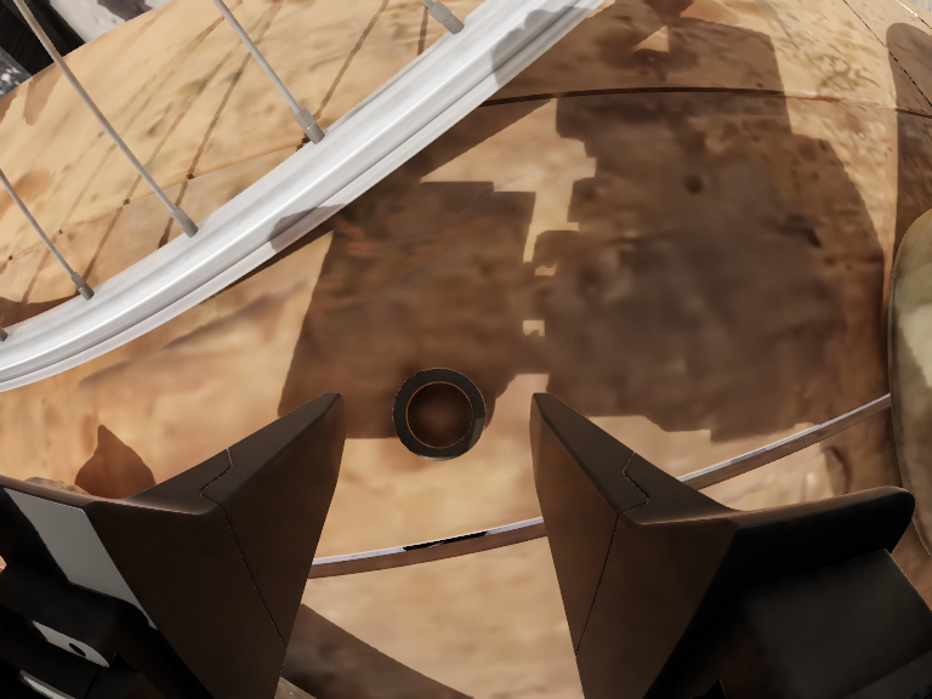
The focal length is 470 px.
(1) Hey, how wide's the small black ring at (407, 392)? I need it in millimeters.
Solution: 26 millimeters
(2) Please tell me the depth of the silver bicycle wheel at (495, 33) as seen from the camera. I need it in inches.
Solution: 3.8 inches
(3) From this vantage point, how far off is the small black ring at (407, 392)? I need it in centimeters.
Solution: 13.1 centimeters
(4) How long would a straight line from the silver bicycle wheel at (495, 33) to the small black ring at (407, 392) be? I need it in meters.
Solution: 0.098 meters
